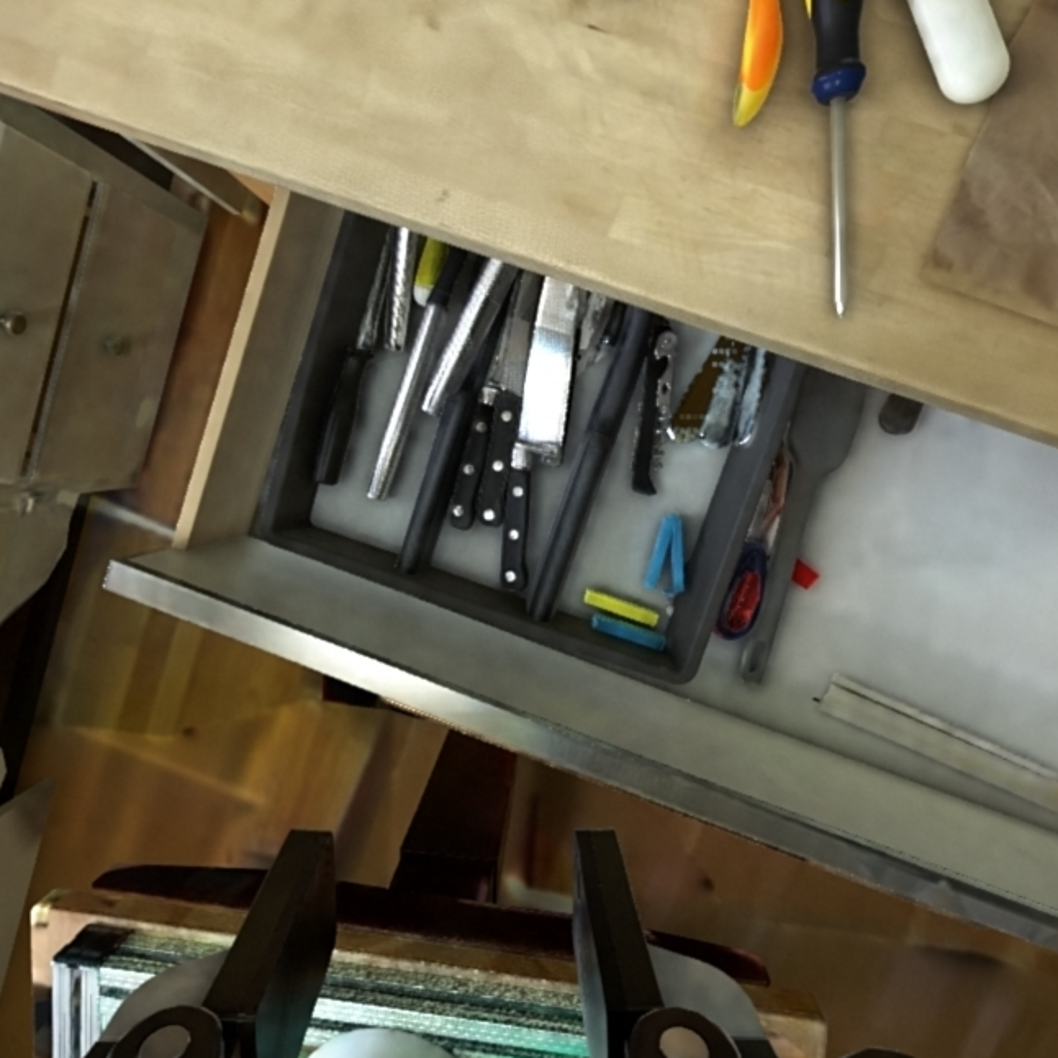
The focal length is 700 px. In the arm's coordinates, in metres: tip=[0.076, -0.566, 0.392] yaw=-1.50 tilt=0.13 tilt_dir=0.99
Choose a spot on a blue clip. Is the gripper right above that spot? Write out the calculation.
Blue clip: pixel (660, 551)
Spot straight below the gripper: (547, 551)
Offset right in the picture: about 0.085 m
Offset up in the picture: about 0.000 m
Picture right, in the arm's axes = (cos(yaw), sin(yaw)) = (cos(-1.50), sin(-1.50)) = (0.071, -0.997)
Picture up, in the arm's axes = (-sin(yaw), cos(yaw)) = (0.997, 0.071)
Move = offset right * picture right + offset up * picture up = 0.085 * (0.071, -0.997) + 0.000 * (0.997, 0.071) = (0.006, -0.085) m
Target = tip + move = (0.076, -0.566) + (0.006, -0.085) = (0.082, -0.651) m
Distance to move = sqrt(0.006^2 + (-0.085)^2) = 0.085 m
Lined up (within 0.02 m)? 0.085 >= 0.02, so no
